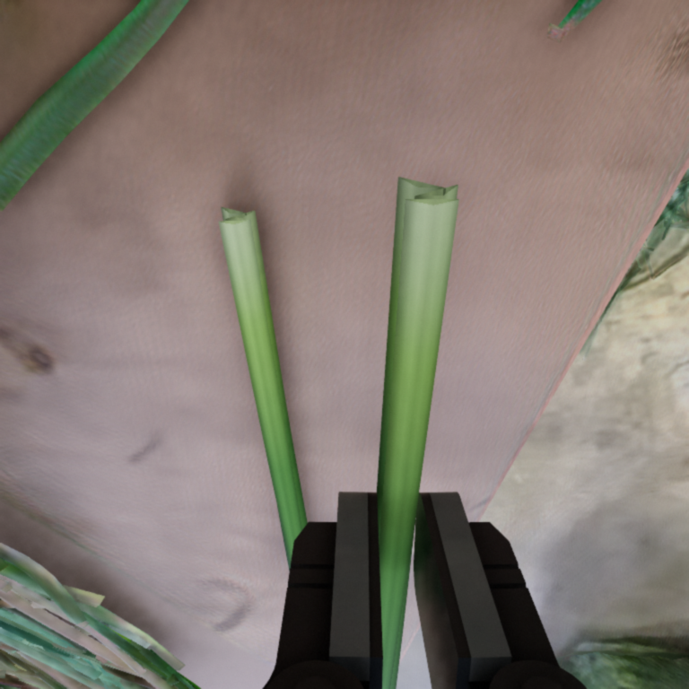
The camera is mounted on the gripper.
- the green leaf located at <579, 12> approach depth from the gripper tips (inches): 1
- the loose green leaf located at <91, 72> approach depth from the gripper tips (inches): 1
- finger alignment to the green leaf located at <579, 12> (inches): 1 right, 3 up
